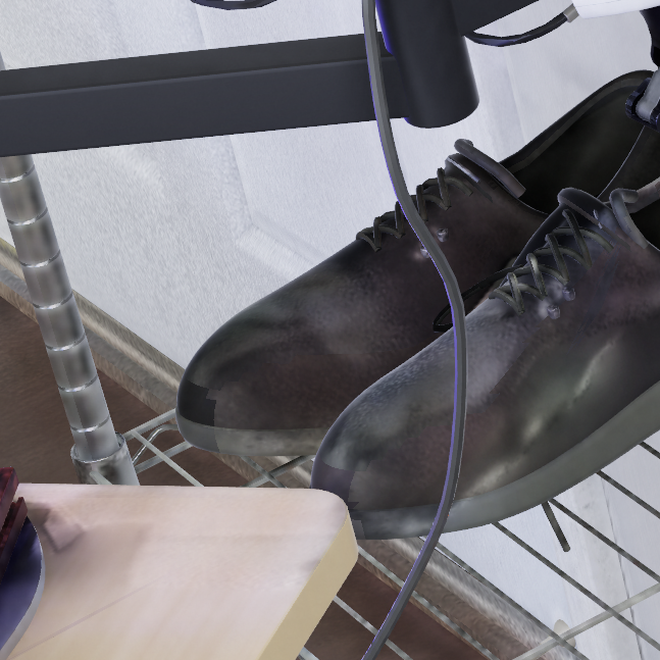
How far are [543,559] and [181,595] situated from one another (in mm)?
343

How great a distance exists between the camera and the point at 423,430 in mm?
2258

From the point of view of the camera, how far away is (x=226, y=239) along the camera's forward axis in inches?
133.36

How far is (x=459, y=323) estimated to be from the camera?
1.584 meters

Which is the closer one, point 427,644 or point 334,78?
point 334,78

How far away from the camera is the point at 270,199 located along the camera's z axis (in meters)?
3.281

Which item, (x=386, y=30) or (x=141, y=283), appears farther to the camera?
(x=141, y=283)

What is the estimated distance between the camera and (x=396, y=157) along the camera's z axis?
1530 millimetres

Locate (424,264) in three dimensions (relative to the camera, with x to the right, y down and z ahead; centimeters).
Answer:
(4.8, -3.3, 240.9)

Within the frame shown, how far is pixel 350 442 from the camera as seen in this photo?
2.263 metres

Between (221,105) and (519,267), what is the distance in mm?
766

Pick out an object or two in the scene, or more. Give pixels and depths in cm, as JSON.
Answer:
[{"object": "black shoe", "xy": [643, 299], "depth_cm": 230.3}]

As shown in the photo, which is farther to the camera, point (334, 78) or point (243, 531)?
point (243, 531)

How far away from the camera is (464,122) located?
288.7 cm

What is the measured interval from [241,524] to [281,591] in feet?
0.202

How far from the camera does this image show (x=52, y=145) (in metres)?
1.571

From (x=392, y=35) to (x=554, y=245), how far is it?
2.565 feet

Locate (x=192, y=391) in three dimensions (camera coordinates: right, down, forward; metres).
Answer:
(-0.070, 0.031, 2.402)
